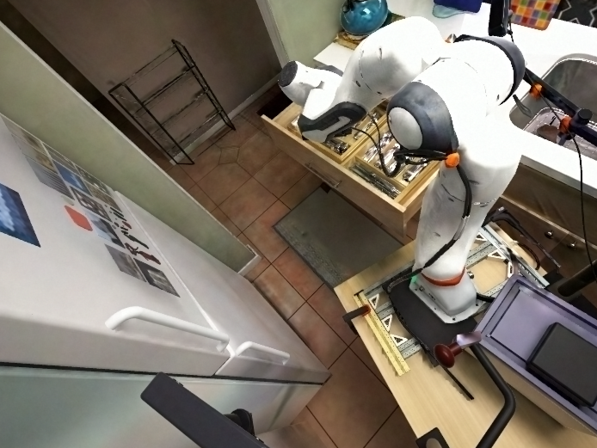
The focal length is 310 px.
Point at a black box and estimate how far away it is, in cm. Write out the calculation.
Location: (567, 355)
Edges: (557, 387), (587, 340)
Apparent size = sqrt((587 - 557)^2 + (387 - 340)^2) = 56 px
Actual size: about 11.4 cm
Depth = focal length * actual size / apparent size = 310 * 11.4 / 56 = 63.1 cm
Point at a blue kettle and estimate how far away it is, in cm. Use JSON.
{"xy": [365, 19], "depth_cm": 129.9}
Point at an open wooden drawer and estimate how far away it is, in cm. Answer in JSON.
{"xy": [356, 193], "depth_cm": 119.4}
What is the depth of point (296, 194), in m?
2.226
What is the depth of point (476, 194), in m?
0.492
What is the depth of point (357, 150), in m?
1.297
